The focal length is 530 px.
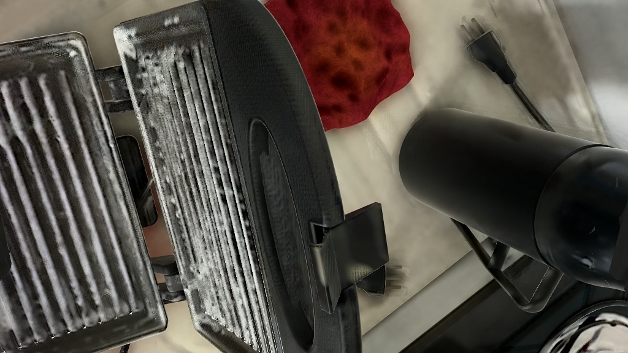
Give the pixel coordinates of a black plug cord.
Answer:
[489,55]

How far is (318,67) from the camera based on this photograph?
16.52 inches

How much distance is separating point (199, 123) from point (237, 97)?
64 millimetres

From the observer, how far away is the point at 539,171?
321 mm

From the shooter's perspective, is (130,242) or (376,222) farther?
(130,242)

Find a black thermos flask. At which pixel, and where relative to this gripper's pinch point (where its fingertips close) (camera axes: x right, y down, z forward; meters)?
[481, 163], offset (0.117, -0.015, 0.298)

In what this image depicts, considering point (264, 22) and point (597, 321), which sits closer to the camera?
point (264, 22)

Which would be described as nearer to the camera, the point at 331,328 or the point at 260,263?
the point at 331,328

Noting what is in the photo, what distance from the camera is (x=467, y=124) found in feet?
1.356

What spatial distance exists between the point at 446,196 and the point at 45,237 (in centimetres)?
29.2

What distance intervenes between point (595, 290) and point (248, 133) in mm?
389

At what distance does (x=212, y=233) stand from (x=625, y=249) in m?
0.271

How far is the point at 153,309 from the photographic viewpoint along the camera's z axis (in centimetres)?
39.5

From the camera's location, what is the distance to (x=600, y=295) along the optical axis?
477mm

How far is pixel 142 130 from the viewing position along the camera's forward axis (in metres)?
0.347

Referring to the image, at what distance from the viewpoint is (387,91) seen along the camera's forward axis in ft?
1.438

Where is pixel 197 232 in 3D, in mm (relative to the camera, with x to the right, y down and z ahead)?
(-75, 36, 336)

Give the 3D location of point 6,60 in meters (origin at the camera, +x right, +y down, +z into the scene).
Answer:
(-0.192, -0.072, 0.328)

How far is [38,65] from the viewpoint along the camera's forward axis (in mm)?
339
